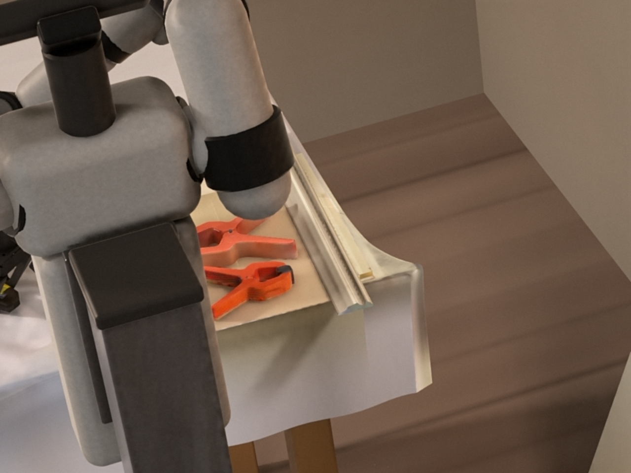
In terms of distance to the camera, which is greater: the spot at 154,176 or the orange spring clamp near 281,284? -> the orange spring clamp near 281,284
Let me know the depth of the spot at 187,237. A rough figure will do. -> 8 ft
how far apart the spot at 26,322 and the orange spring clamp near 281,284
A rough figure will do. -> 1 ft
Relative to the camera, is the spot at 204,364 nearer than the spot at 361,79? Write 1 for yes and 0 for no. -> 1
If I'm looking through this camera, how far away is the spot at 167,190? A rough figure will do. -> 8 ft
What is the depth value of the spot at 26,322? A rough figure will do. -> 9 ft
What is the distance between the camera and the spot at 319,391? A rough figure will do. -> 9 ft
